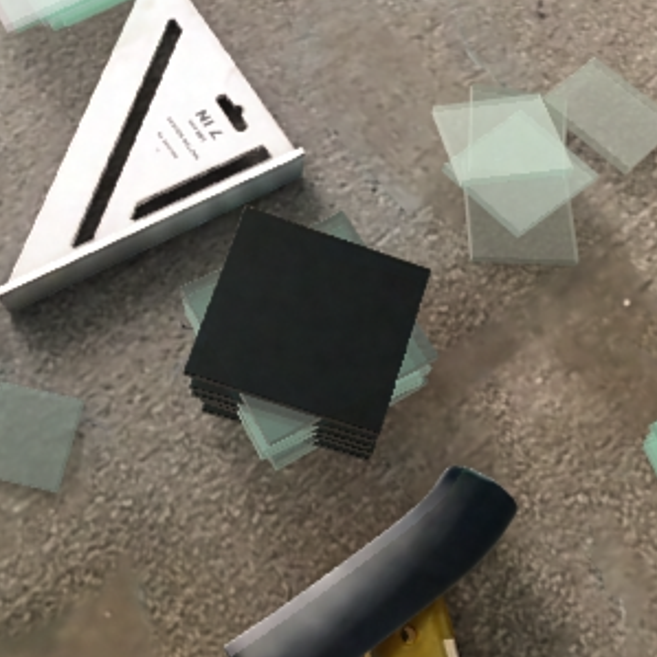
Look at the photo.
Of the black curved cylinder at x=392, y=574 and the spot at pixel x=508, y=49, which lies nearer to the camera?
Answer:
black curved cylinder at x=392, y=574
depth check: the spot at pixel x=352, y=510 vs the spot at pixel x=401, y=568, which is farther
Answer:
spot at pixel x=352, y=510
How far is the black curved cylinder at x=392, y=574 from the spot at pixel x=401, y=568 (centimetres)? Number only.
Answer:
0.5
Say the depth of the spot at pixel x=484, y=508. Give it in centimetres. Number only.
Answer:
31.3
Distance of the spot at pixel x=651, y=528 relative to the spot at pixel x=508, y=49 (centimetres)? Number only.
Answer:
31.4
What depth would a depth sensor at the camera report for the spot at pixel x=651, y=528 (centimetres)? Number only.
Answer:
37.2
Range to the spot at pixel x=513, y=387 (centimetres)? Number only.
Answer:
39.9
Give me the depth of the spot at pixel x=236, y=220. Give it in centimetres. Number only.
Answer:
42.7
